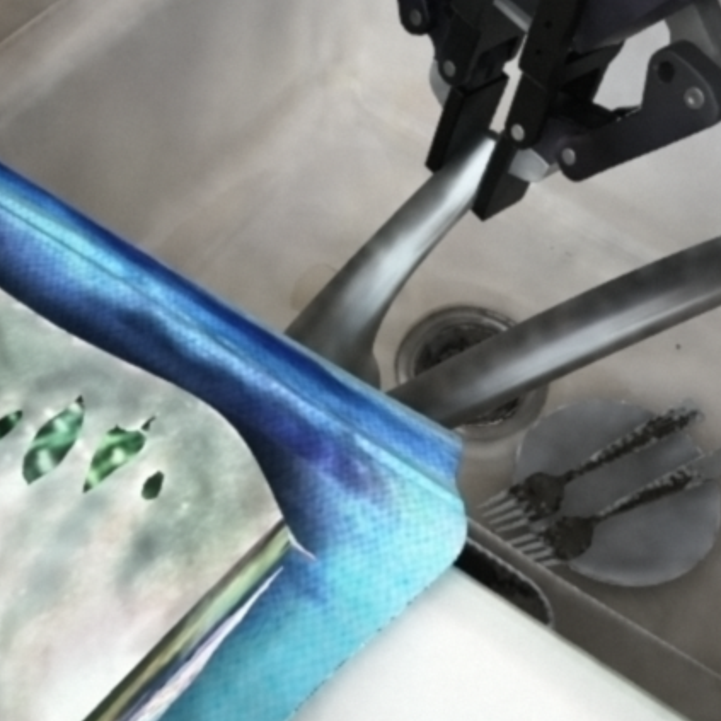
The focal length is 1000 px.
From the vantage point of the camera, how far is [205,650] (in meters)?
0.142

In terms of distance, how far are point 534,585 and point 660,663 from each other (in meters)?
0.064

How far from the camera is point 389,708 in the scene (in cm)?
16.7

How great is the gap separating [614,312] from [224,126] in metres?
0.455

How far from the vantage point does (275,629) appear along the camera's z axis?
0.169m

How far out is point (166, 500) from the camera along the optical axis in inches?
6.18

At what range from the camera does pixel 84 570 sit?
148mm

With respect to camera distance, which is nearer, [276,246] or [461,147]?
[461,147]

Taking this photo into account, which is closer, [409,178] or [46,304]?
[46,304]

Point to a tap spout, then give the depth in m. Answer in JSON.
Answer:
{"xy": [553, 331], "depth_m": 0.394}

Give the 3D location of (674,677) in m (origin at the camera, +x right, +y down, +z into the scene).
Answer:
(0.137, 0.138, 0.439)

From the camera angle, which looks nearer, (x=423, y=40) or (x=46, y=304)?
(x=46, y=304)

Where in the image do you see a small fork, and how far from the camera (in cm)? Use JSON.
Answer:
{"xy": [547, 500], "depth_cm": 65.0}

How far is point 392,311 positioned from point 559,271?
0.142m

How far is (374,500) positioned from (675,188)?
2.103 ft

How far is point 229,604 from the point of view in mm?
164

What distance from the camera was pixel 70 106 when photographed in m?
0.610

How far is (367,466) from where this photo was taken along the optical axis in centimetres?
18.6

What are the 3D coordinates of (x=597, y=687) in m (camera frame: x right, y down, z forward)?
(0.041, 0.056, 0.173)
